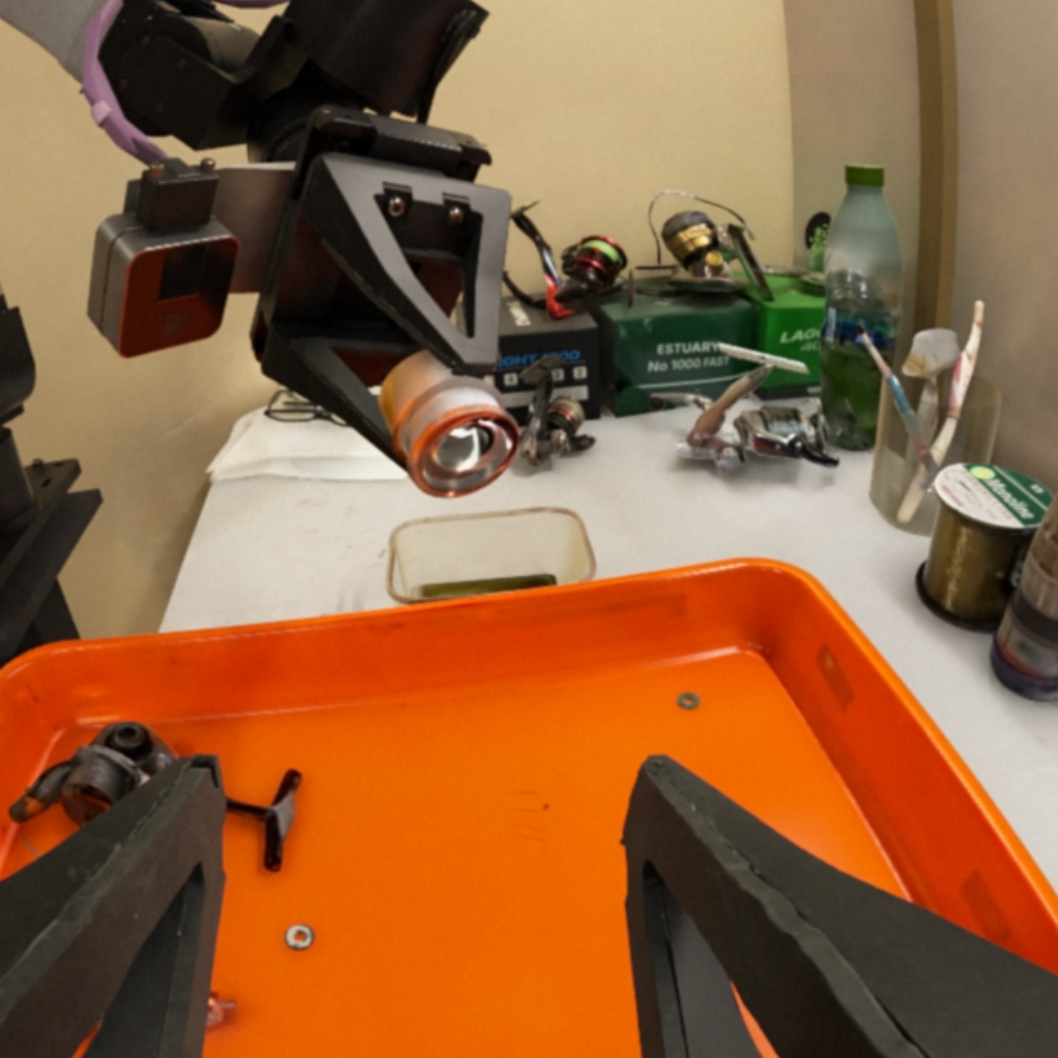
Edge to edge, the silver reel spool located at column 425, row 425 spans 0.033 m.
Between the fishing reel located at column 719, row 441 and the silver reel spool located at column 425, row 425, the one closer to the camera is the silver reel spool.
